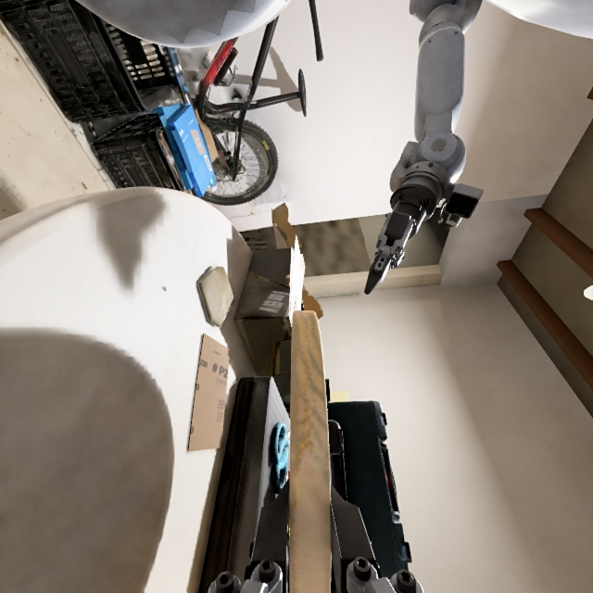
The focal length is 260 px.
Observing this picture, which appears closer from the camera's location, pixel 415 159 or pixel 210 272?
pixel 210 272

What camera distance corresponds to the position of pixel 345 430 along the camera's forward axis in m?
0.633

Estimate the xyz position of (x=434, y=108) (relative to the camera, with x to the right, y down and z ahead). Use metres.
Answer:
(0.231, -0.315, 0.441)

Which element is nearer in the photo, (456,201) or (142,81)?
(456,201)

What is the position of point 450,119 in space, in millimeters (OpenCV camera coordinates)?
(255, -291, 433)

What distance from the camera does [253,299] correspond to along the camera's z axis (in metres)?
0.462

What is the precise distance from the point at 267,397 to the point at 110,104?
3.725 feet

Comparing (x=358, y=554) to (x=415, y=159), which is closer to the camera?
(x=358, y=554)

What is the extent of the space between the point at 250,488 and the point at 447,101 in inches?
25.32

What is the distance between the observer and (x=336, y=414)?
65.9 centimetres

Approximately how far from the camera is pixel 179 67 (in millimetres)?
1166

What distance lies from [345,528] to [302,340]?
9.1 centimetres

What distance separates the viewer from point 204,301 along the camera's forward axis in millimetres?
327

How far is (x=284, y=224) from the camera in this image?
69.3cm

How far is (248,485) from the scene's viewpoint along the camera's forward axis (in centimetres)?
31.9

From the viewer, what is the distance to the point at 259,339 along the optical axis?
1.508ft

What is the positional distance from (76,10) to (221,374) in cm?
113.0
